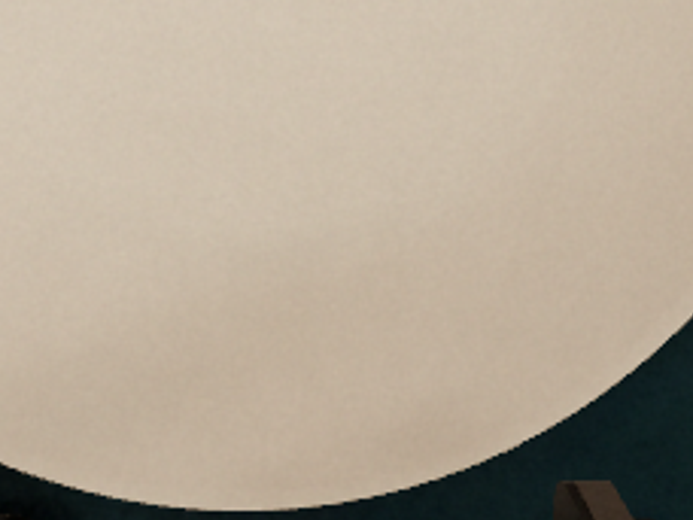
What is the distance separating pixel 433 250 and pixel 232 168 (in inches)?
1.66

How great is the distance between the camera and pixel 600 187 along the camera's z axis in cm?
21.7

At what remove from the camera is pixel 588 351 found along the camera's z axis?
220 millimetres

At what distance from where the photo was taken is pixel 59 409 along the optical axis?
8.68 inches

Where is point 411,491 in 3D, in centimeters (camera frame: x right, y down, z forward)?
(1.3, 4.8, 24.9)

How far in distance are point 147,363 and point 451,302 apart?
6.0 centimetres

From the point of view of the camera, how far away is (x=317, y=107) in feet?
0.70

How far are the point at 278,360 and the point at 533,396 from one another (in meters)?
0.05

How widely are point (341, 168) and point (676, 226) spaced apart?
0.205 feet

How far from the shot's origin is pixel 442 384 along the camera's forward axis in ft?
0.74

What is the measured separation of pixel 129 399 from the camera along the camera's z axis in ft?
0.73

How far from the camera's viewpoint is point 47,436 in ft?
0.72

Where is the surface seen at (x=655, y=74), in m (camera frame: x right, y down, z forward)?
(0.056, -0.034, 0.210)

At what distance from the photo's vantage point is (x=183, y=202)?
8.62 inches

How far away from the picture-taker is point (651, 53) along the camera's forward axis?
0.21 metres

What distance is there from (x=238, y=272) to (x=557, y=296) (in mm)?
61

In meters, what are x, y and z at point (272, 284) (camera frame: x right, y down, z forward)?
(-0.015, 0.005, 0.225)

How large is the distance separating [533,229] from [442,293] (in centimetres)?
2.1
